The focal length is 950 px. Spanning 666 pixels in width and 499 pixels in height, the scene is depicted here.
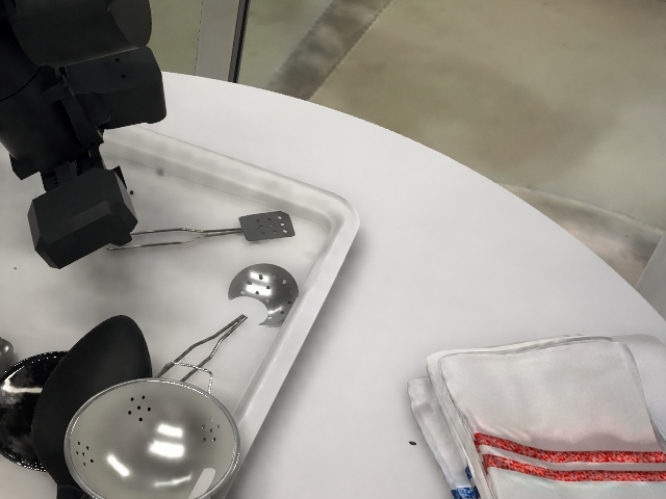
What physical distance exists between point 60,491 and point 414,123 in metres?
1.868

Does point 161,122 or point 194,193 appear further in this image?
point 161,122

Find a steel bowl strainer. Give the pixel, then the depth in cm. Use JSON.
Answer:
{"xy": [130, 471], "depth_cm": 56.4}

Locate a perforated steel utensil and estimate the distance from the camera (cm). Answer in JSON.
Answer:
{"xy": [266, 269], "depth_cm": 70.6}

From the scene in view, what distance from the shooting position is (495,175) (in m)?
2.202

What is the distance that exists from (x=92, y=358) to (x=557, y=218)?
5.430ft

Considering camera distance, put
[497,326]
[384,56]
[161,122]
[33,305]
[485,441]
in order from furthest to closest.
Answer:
[384,56] → [161,122] → [497,326] → [33,305] → [485,441]

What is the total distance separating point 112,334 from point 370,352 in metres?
0.188

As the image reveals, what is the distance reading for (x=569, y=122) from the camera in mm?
2457

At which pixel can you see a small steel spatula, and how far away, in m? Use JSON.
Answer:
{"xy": [250, 225], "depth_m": 0.755}

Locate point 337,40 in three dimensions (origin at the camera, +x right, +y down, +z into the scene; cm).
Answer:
(1.3, -56.0, 255.0)

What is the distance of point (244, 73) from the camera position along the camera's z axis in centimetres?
232.7

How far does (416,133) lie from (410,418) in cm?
167.5

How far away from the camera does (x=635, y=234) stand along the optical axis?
2.130 m

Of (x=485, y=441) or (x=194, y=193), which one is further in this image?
(x=194, y=193)

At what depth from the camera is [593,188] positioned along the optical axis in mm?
2240

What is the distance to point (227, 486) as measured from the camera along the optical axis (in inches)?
21.70

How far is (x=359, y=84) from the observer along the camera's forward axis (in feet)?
7.852

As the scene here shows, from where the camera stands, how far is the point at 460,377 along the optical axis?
61.2 cm

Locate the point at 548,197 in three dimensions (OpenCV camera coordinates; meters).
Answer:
(0.492, -0.120, 2.176)
